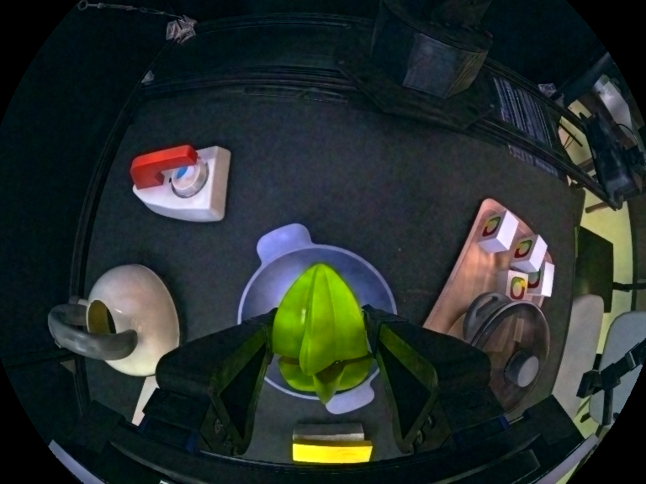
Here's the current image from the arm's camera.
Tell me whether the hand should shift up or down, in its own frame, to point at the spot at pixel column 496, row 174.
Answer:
up
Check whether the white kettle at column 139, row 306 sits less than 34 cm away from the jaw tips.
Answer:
yes
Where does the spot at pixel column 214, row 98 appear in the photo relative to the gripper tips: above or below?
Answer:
above
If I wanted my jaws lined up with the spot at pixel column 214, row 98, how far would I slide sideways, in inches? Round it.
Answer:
left by 6 in
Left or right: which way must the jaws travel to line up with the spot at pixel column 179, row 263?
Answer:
left
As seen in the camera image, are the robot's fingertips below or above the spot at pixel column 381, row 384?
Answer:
above
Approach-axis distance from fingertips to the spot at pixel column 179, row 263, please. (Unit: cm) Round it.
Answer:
9 cm
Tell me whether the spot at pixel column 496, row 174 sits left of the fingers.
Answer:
no
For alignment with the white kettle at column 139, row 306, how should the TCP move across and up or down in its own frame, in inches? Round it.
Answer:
left by 7 in and down by 1 in
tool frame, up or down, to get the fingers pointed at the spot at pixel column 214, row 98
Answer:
up
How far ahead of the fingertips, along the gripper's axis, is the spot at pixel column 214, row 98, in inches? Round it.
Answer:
8 in
